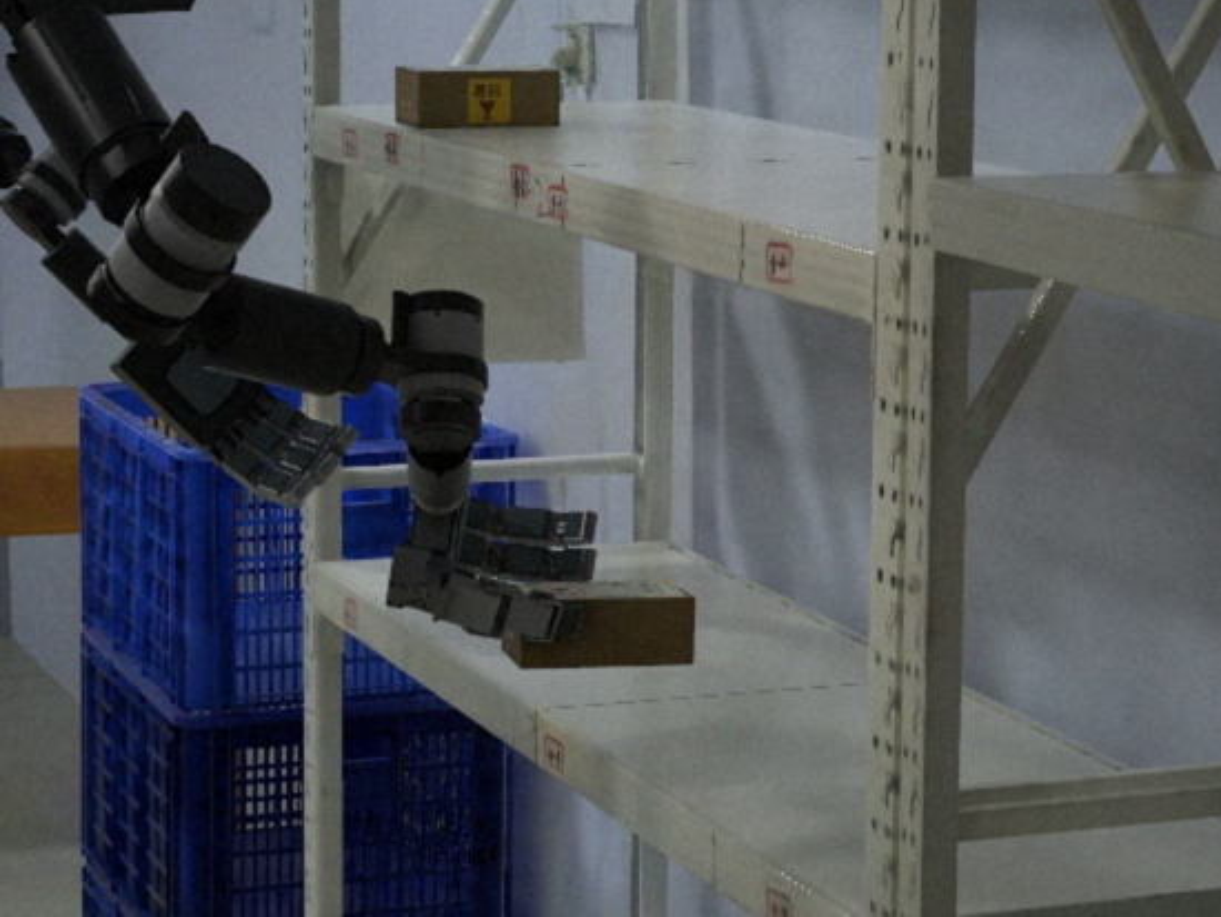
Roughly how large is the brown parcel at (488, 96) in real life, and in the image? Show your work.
Real span: about 16.0 cm
Edge pixels: (395, 96), (558, 96)
Span in the image = 558 - 395 = 163 px
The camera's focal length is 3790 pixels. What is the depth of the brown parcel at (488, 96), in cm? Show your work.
Depth = focal length * real span / span in the image = 3790 * 16.0 / 163 = 372.0 cm
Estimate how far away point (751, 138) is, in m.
3.59
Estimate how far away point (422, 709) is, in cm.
461.0
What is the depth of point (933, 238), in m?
2.53
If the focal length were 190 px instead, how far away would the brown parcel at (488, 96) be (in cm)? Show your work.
Depth = focal length * real span / span in the image = 190 * 16.0 / 163 = 18.7 cm
